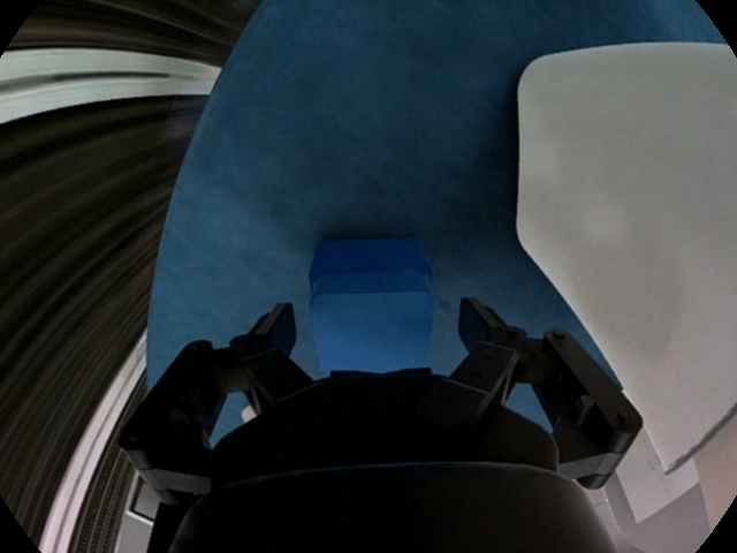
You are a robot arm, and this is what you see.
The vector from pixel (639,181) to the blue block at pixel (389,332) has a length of 12.8 centimetres.
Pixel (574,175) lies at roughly 9.8 centimetres from the camera.
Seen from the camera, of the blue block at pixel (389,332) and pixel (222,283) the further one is pixel (222,283).
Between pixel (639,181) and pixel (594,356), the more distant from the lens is pixel (594,356).
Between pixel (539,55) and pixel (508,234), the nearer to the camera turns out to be pixel (539,55).
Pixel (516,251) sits 18.8 centimetres from the camera.
